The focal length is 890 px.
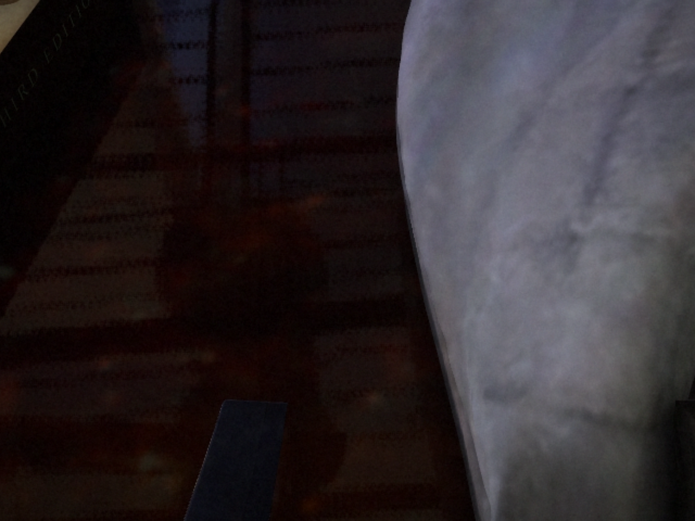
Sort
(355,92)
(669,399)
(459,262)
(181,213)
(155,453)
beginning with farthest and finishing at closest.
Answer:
(355,92)
(181,213)
(155,453)
(459,262)
(669,399)

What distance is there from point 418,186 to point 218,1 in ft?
0.393

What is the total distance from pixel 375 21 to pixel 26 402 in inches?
5.21

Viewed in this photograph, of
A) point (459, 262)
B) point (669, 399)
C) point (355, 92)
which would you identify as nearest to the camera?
point (669, 399)

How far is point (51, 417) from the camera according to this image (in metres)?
0.163

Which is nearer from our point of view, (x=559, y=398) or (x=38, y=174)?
(x=559, y=398)

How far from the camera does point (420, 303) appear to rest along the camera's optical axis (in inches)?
6.88

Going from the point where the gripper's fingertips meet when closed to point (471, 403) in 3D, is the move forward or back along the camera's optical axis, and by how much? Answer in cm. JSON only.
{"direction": "forward", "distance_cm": 2.1}

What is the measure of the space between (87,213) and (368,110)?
0.228 feet

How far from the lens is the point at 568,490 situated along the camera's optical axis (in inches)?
3.70

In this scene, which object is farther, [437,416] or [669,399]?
[437,416]

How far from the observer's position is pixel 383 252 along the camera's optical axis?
0.603 ft

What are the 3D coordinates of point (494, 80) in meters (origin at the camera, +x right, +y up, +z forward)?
(0.023, 0.028, 0.136)

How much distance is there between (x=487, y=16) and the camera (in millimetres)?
149

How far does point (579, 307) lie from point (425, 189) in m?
0.055

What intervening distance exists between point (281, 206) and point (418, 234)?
50 millimetres

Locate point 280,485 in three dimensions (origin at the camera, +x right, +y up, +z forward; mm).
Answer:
(-6, -22, 85)

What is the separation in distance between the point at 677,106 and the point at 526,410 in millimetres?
39

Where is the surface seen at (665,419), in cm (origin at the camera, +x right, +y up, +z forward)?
(3.4, -1.7, 9.5)

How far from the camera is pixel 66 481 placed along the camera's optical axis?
154mm

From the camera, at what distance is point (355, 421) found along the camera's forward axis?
0.159m

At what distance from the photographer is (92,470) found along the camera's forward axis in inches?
6.12

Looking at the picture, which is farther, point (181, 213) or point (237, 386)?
point (181, 213)

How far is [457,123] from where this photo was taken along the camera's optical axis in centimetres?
14.2

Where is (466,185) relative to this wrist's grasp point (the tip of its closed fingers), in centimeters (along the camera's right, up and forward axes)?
(0.3, 3.5, 3.1)

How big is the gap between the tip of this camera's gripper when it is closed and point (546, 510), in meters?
0.010

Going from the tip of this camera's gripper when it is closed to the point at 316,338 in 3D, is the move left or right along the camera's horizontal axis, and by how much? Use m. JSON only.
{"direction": "left", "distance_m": 0.021}
